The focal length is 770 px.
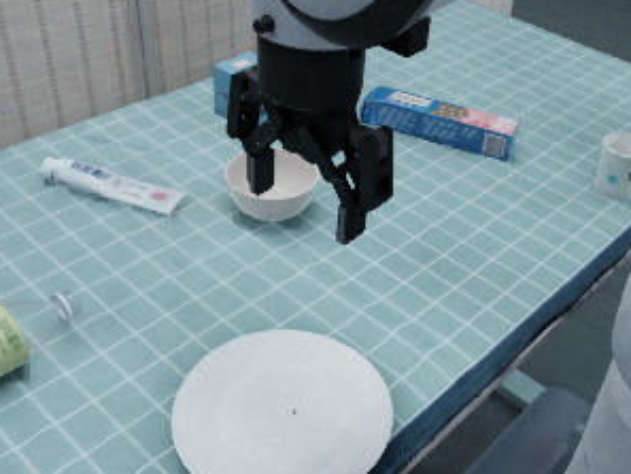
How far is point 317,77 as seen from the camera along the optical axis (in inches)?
20.06

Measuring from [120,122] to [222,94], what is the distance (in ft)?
0.504

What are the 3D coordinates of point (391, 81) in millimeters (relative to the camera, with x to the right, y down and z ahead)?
(132, -268, 1324)

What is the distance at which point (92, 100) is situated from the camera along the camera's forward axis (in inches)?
58.70

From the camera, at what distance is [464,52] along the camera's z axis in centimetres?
143.5

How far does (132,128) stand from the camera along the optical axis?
1.162 metres

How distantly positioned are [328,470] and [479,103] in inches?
30.24

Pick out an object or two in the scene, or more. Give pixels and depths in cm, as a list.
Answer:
- white toothpaste tube (124, 188): 102.4 cm
- white paper cup (623, 166): 102.3 cm
- white plate (268, 428): 74.4 cm

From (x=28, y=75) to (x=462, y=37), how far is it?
0.790 meters

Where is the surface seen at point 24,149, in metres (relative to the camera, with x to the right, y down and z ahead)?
(-0.394, -0.120, 1.102)

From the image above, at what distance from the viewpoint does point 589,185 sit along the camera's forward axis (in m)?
1.094

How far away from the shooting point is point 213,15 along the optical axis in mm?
1613

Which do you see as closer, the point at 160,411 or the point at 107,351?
the point at 160,411

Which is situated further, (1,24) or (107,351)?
(1,24)

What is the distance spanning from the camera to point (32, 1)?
52.17 inches

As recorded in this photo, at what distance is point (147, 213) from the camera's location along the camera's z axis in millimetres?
1005

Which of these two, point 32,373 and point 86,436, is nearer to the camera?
point 86,436

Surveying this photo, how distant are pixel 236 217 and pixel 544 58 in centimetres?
75.4
